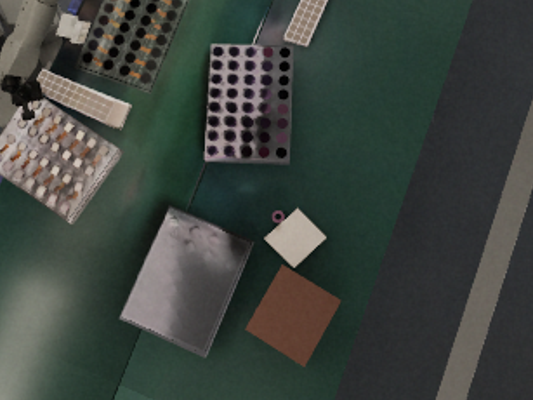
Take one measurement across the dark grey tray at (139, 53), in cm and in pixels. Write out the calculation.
Real size ≈ 32.7 cm
Edges: (95, 15), (169, 46)
Apparent size = √((169 - 95)² + (46 - 15)²) = 80 px
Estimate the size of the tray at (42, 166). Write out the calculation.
Real size ≈ 33.1 cm
Edges: (24, 192), (76, 119)
Apparent size = √((76 - 24)² + (192 - 119)²) = 90 px
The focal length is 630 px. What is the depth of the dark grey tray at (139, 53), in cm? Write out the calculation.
Distance = focal length × real size / apparent size = 630 × 32.7 / 80 = 257.5 cm
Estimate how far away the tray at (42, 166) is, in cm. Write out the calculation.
Distance = focal length × real size / apparent size = 630 × 33.1 / 90 = 231.7 cm
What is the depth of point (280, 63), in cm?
233.7
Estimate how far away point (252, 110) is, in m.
2.312
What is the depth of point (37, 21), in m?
1.984
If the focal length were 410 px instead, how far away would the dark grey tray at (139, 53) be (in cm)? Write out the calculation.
Distance = focal length × real size / apparent size = 410 × 32.7 / 80 = 167.6 cm
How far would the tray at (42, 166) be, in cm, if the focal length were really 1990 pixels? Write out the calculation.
Distance = focal length × real size / apparent size = 1990 × 33.1 / 90 = 731.9 cm
